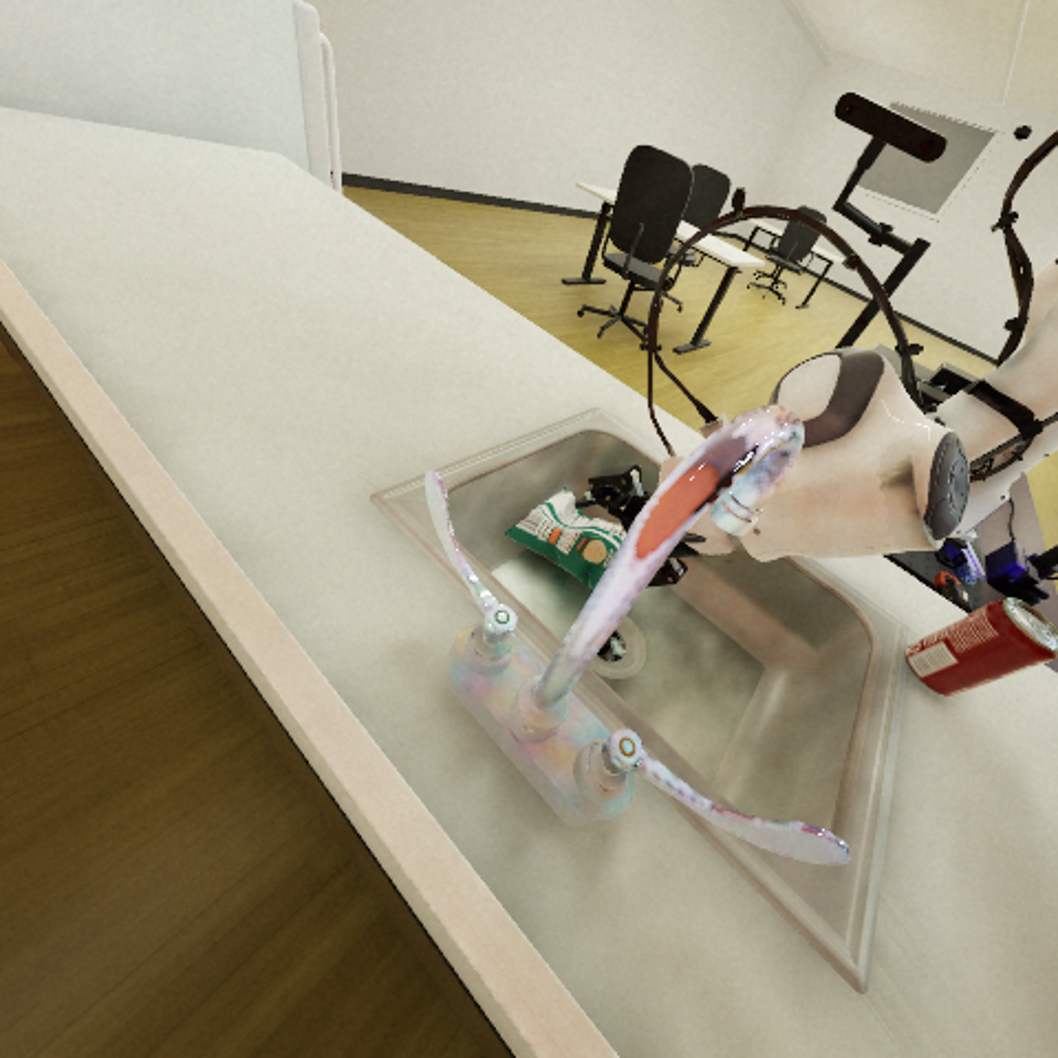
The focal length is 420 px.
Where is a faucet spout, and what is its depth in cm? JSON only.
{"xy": [721, 468], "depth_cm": 13.2}
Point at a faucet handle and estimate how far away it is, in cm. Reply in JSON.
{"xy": [629, 752], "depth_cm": 22.6}
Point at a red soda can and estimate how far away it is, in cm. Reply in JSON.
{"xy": [1032, 638], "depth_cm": 34.8}
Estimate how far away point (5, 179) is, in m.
0.570
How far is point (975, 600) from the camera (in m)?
0.638
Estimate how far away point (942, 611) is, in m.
0.522
